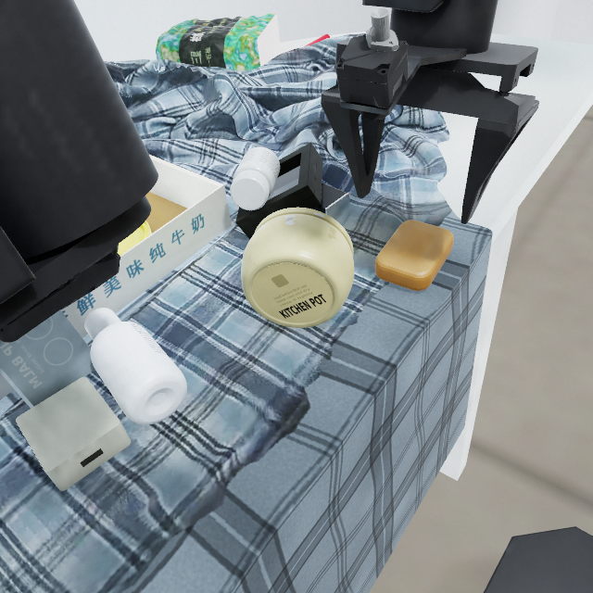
the white pill bottle @ (265, 163) vs the white lotion bottle @ (144, 394) farther ... white pill bottle
the pale yellow round pot @ (312, 271) distance from lens (cm) ... 33.7
deeper object, the pale square adapter @ (76, 412) vs pixel (369, 83) ... pale square adapter @ (76, 412)
depth of pixel (138, 339) (cm) ... 33.6
deeper of pixel (48, 297) and pixel (299, 311) ... pixel (299, 311)
